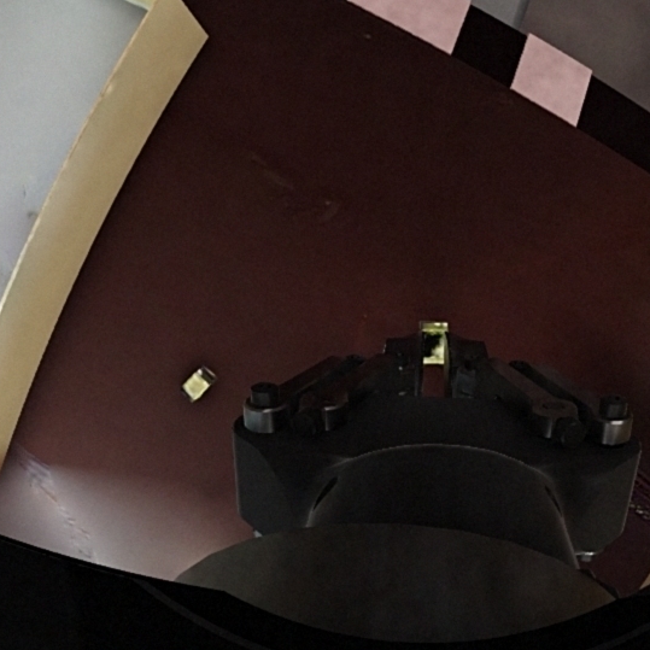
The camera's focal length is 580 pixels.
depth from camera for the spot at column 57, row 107 25.3 cm.
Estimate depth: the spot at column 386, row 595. 4.4 cm.
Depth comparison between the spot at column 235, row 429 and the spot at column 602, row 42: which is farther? The spot at column 602, row 42.
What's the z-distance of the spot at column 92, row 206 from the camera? 24.2 cm.
